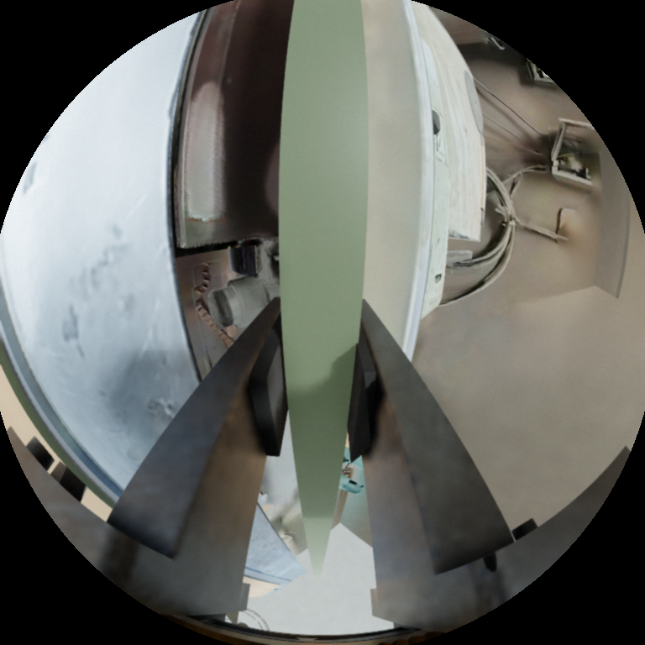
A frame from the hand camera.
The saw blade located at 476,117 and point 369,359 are 108.6 cm apart.
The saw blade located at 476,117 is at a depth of 48.6 cm.
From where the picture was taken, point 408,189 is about 16.1 cm away.
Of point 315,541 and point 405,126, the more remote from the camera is point 405,126.
